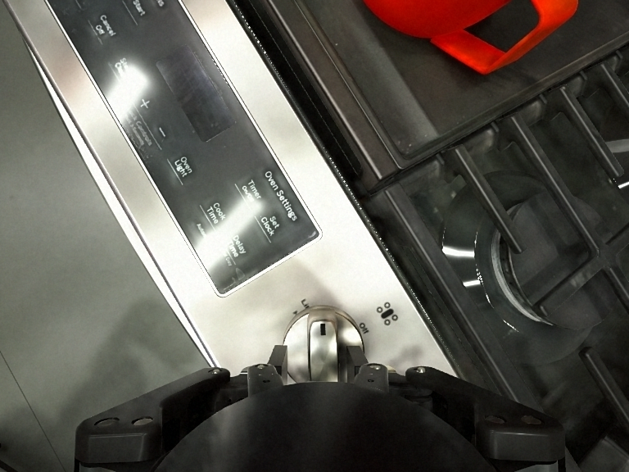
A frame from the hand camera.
[request] Before grasping the stove grate located at (398, 220), what lateral and vertical alignment move is needed? Tell me briefly.
[reply] That's 51 mm right and 81 mm up.
[request] Before grasping the surface at (451, 122), what lateral and vertical alignment move is needed? Tell me briefly.
[reply] That's 95 mm right and 152 mm up.
[request] Before grasping the surface at (325, 171), what lateral and vertical alignment move is needed? Tell me briefly.
[reply] That's 6 mm right and 115 mm up.
[request] Before grasping the surface at (431, 43), what lateral and vertical alignment move is needed? Tell me briefly.
[reply] That's 84 mm right and 213 mm up.
[request] tcp to the stove grate located at (398, 220) along the approach axis, how far
Tell me briefly.
[reply] Close to 19 mm.
